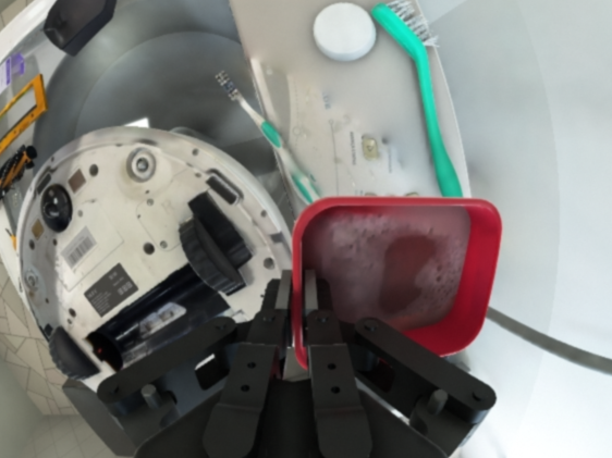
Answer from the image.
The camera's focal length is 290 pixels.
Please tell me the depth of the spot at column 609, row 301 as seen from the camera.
Somewhere near 20.1 centimeters.

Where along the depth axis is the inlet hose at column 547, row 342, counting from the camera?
The depth is 22.5 centimeters.

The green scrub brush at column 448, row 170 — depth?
The depth is 25.9 centimeters.

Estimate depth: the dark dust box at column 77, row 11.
Around 19.8 centimeters.

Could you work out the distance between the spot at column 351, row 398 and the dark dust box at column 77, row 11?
Best guess: 44.6 centimeters.

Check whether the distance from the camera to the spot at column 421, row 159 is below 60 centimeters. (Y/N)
Y

